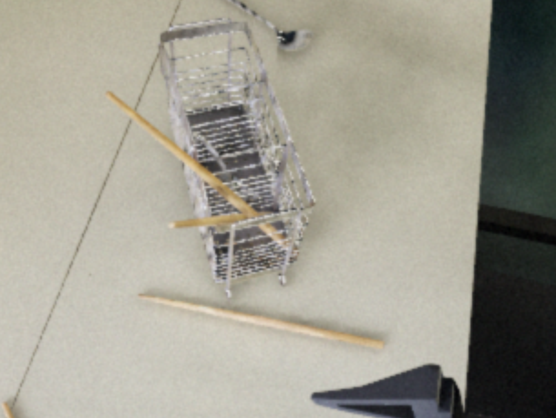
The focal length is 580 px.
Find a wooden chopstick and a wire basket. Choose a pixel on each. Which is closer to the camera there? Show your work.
Wooden chopstick: pixel (217, 187), depth: about 44.8 cm
Wire basket: pixel (219, 240), depth: about 56.5 cm
Depths: 44.8 < 56.5
Answer: wooden chopstick
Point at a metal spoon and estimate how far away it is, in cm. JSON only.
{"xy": [290, 41], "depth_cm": 71.4}
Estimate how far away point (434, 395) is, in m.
0.295
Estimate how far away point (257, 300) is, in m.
0.566
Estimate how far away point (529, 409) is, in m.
1.064
